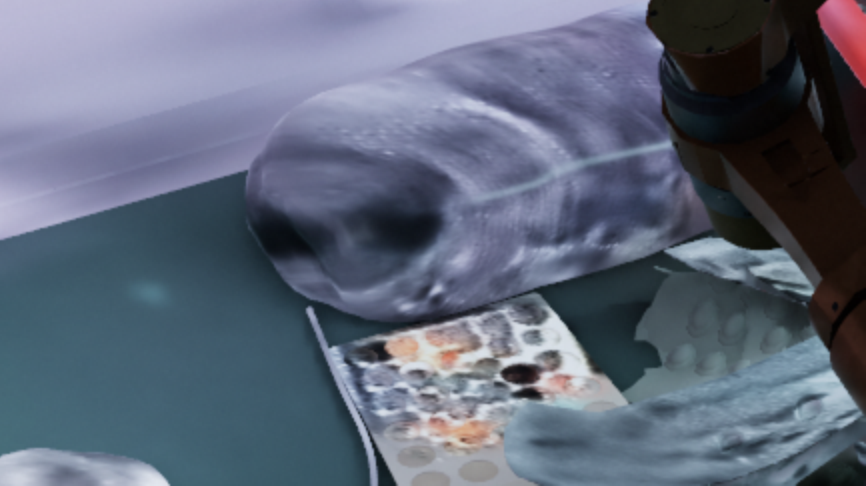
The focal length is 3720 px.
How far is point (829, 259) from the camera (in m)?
1.63
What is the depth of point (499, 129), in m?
2.35
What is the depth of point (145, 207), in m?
2.46
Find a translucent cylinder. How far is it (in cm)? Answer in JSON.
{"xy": [577, 133], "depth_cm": 234.5}
